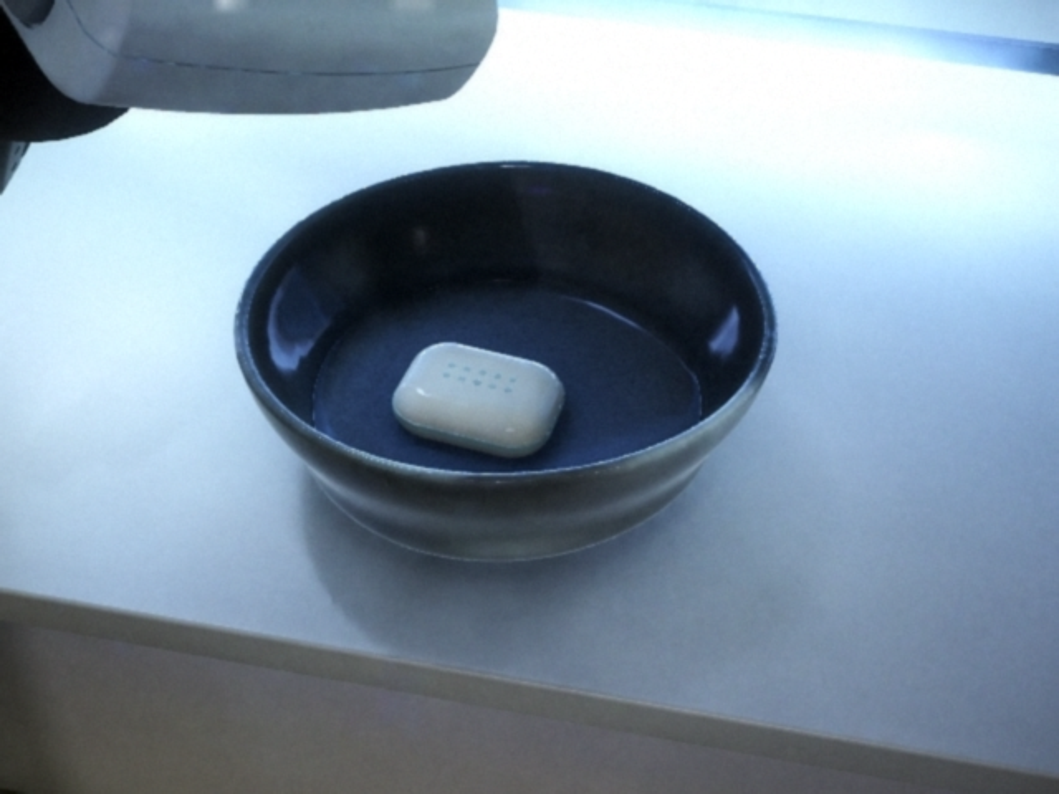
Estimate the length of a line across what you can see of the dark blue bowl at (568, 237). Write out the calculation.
Physical span ≈ 17.9 cm
Edge pixels: (238, 360), (772, 360)
Span in pixels = 772 − 238 = 534 px
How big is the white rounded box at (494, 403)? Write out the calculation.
Physical span ≈ 5.9 cm
Edge pixels: (402, 380), (557, 419)
Span in pixels = √((557 − 402)² + (419 − 380)²) = 160 px
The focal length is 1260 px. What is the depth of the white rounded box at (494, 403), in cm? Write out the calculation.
Distance = focal length × physical span ÷ span in pixels = 1260 × 5.9 ÷ 160 = 46.5 cm
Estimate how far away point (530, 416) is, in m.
0.455
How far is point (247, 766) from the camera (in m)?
0.501
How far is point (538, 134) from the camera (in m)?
0.655
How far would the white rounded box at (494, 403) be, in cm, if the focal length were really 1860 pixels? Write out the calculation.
Distance = focal length × physical span ÷ span in pixels = 1860 × 5.9 ÷ 160 = 68.6 cm
